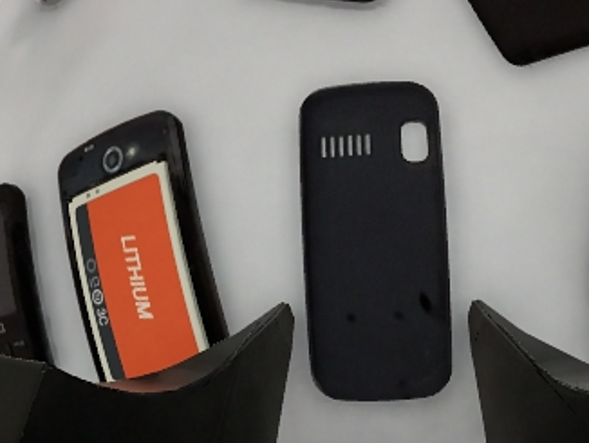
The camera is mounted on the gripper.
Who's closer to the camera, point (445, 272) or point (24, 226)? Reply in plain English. Point (445, 272) sits closer.
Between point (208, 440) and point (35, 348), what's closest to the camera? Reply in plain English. Point (208, 440) is in front.
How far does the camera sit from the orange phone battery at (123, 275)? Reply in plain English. Roughly 17 centimetres from the viewpoint.
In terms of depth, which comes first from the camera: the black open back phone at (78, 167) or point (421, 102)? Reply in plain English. That's point (421, 102).
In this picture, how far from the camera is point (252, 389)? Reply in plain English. Estimated at 11 centimetres.
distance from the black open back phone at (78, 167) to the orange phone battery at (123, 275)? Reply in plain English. Straight line: 6 centimetres.
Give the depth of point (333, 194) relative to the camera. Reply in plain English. 16 centimetres.
